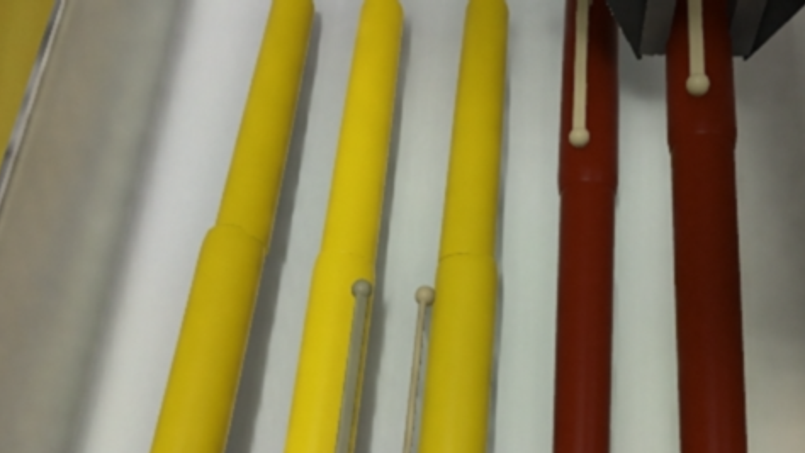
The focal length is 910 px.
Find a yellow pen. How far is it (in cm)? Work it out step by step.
Position in the image: (265, 124)
Edge pixels: (241, 118), (291, 128)
Size in the image = sqrt((291 - 241)**2 + (128 - 118)**2) = 51 px
Real size ~ 1.2 cm
Depth = focal length * real size / size in the image = 910 * 1.2 / 51 = 21.4 cm
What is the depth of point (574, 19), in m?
0.230
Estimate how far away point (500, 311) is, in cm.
21.2
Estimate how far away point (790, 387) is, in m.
0.200
